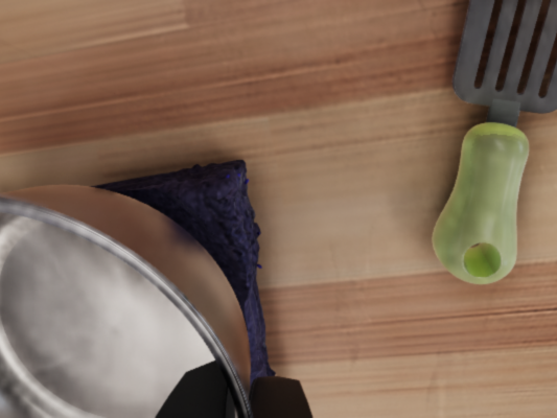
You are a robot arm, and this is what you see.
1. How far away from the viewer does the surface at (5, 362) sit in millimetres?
206 mm
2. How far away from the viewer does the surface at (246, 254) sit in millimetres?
189 mm
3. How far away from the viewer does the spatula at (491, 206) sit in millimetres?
175 mm
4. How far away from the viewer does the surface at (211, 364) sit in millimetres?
155 mm
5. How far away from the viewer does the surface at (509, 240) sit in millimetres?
176 mm
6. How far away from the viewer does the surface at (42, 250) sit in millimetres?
188 mm
